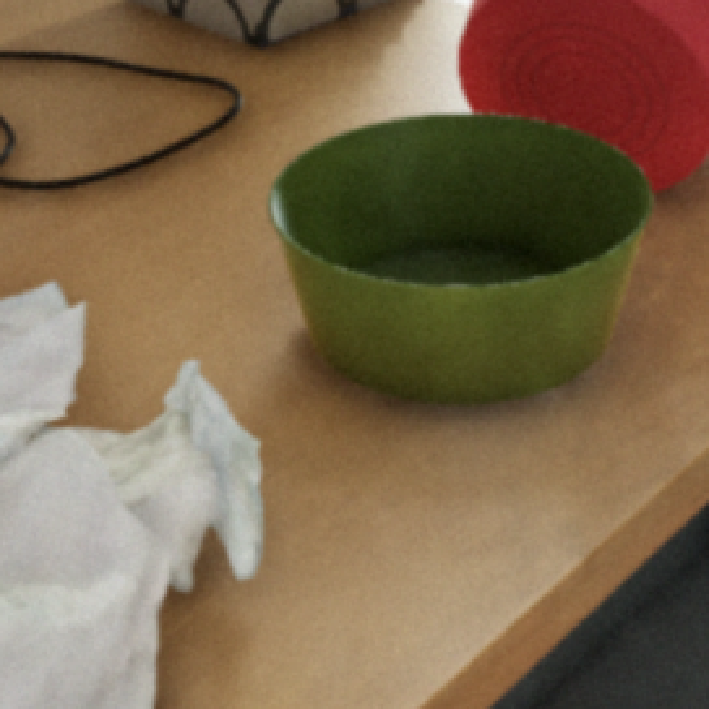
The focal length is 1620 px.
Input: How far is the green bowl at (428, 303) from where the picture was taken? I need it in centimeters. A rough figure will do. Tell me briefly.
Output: 47 cm.
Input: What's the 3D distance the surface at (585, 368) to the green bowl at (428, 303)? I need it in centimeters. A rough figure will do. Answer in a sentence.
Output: My estimate is 7 cm.
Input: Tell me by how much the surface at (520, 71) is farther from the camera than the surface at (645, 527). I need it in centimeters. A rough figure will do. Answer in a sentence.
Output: My estimate is 13 cm.
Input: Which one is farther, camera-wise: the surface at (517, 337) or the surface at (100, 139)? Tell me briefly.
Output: The surface at (100, 139), by depth.
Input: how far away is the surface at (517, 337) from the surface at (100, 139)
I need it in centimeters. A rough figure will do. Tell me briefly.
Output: Approximately 26 cm.
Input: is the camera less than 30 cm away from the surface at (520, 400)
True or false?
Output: false
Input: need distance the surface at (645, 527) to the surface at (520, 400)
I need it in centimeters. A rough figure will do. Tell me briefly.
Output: Straight line: 6 cm.
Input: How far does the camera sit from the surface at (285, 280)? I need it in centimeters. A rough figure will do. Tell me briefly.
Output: About 57 cm from the camera.
